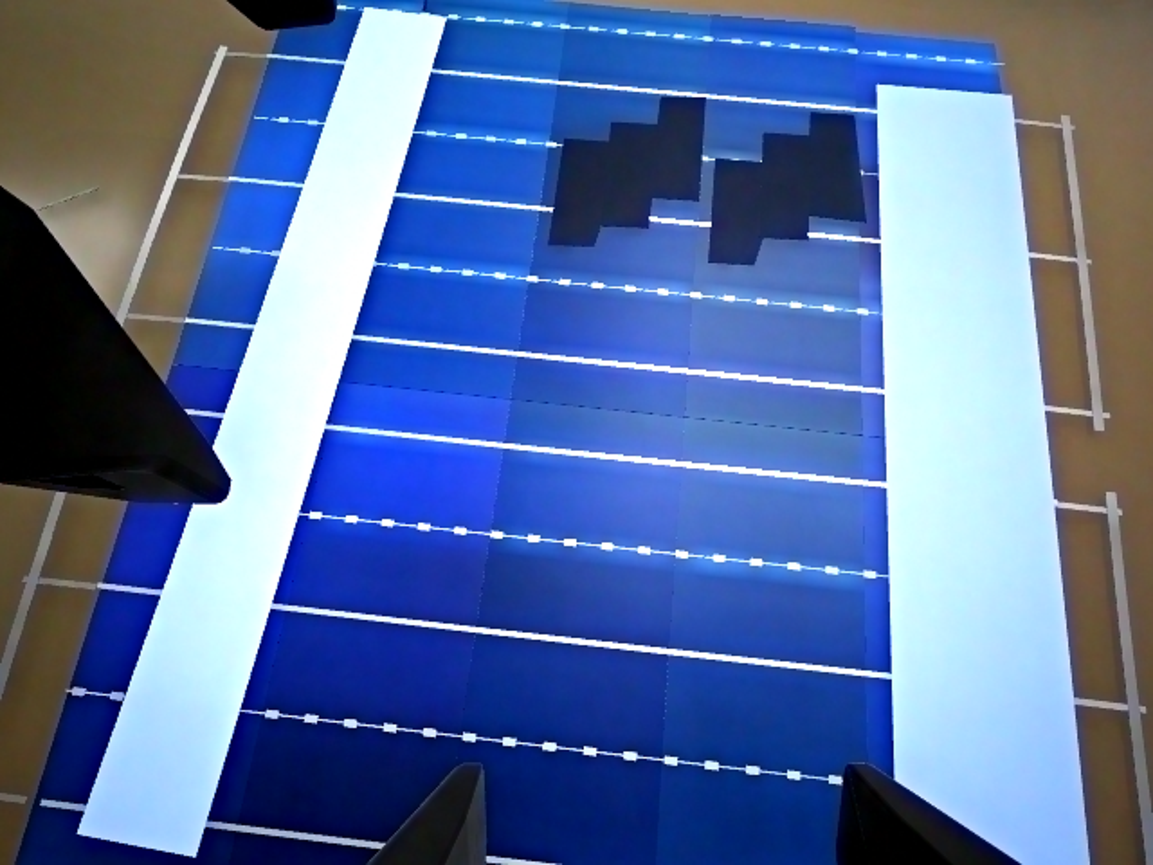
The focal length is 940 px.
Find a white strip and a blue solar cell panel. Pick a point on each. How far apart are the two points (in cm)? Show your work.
White strip: at (245, 543), depth ~ 17.3 cm
Blue solar cell panel: at (676, 534), depth ~ 17.5 cm
Offset in the image plane ~ 7.9 cm
Depth offset = 17.5 - 17.3 = 0.2 cm
Total distance = sqrt(offset in the image plane**2 + depth offset**2) = sqrt(7.9**2 + 0.2**2) = 7.9 cm
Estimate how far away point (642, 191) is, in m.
0.206
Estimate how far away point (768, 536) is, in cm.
17.5
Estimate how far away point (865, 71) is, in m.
0.220
